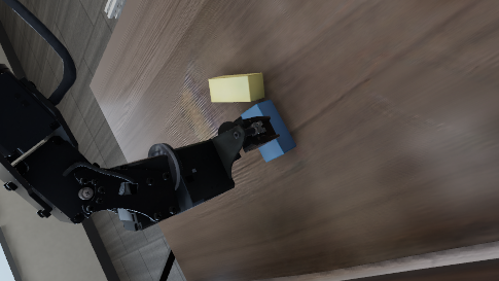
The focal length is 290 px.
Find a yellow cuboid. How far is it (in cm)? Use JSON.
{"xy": [240, 86], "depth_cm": 31.4}
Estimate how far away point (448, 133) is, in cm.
22.5
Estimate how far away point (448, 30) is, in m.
0.21
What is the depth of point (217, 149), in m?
0.24
